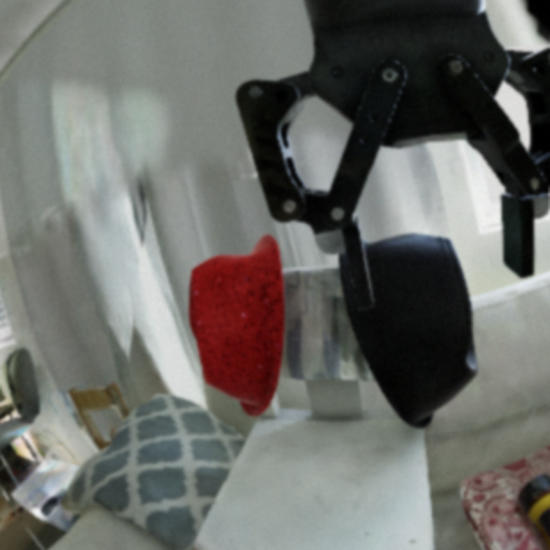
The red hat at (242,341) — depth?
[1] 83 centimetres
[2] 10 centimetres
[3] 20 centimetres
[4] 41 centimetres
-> 4
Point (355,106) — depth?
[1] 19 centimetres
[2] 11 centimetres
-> 2
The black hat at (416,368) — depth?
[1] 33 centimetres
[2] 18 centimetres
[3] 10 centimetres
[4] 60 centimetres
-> 1
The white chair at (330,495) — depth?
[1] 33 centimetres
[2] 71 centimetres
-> 1
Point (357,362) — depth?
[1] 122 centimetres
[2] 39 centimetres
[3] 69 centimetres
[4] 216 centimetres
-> 2
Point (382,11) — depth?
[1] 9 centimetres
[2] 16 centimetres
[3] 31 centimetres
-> 1
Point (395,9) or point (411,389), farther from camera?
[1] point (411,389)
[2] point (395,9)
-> 1
